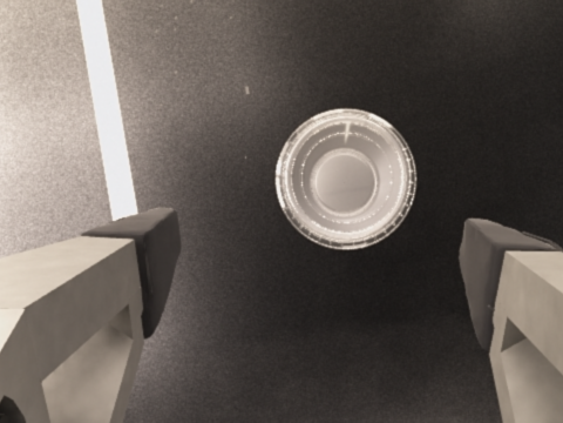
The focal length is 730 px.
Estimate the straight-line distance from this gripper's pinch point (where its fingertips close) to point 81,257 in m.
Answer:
0.06

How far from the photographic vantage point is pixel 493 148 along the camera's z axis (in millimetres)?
280

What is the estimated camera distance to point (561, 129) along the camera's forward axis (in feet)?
0.91

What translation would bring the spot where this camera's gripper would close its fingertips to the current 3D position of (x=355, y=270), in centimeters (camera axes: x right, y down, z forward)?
(2.0, 2.0, 11.2)

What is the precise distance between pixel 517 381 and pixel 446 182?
0.505ft

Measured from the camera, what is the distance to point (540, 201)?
278 millimetres

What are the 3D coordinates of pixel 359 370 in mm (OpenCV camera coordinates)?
(30, 62, 282)

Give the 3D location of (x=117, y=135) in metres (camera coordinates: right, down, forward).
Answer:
(-0.064, -0.030, 0.289)

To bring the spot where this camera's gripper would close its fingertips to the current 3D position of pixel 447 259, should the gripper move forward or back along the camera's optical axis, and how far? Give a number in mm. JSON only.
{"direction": "forward", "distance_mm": 110}

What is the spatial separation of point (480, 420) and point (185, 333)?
0.12m

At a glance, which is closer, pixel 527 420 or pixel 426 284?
pixel 527 420

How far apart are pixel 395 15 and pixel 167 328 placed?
151mm

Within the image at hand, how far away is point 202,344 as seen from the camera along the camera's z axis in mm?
286

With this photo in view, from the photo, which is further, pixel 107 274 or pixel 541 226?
pixel 541 226

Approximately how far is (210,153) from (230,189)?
0.02m

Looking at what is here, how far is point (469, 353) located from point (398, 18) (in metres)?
0.13

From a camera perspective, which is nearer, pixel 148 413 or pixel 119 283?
pixel 119 283

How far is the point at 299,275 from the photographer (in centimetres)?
28.4

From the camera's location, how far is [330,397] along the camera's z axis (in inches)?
11.13

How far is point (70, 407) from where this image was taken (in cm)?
13.3

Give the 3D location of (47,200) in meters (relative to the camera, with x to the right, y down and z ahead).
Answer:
(-0.092, -0.004, 0.290)

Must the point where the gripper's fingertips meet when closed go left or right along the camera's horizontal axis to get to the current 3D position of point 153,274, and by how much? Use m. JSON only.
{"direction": "left", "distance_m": 0.035}

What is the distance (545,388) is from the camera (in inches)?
5.22

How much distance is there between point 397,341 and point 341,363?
0.02m

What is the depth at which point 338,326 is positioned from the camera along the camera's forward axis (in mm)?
283
